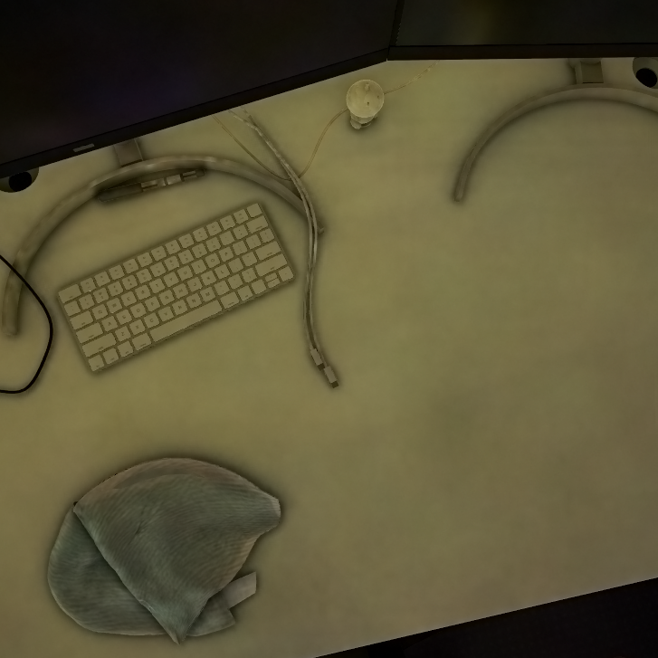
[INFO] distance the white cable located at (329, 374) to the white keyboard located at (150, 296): 24.5 centimetres.
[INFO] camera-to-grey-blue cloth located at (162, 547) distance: 56.8 centimetres.
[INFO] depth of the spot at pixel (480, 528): 61.2 centimetres.
